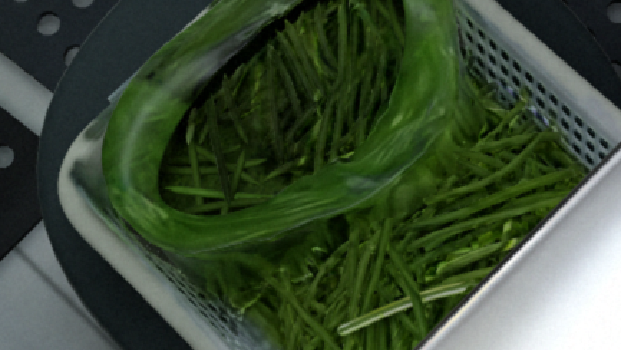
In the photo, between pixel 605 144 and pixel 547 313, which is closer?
pixel 547 313

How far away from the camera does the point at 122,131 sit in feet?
4.14

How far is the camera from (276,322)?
1285mm

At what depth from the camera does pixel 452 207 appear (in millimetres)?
1251

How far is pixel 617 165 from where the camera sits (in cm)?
86.0

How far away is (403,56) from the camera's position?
1260 millimetres

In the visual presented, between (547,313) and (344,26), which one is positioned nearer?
(547,313)

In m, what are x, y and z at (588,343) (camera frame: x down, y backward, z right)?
(0.065, -0.846, 0.108)

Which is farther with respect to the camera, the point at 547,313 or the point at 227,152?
the point at 227,152

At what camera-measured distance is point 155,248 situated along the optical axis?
1.33 meters

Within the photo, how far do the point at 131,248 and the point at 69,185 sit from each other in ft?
0.18

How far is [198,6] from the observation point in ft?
4.65

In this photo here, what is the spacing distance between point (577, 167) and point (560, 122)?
2.8 centimetres

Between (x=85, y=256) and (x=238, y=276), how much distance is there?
0.15 metres

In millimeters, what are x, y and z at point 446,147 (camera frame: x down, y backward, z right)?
(-16, -1242, 77)

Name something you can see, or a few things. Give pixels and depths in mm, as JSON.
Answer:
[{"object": "black rubber floor mat", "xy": [16, 185], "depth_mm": 1741}, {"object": "green bean", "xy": [541, 139], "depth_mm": 1267}]

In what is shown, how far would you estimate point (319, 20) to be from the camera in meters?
1.29

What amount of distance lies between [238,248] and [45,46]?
57.2 cm
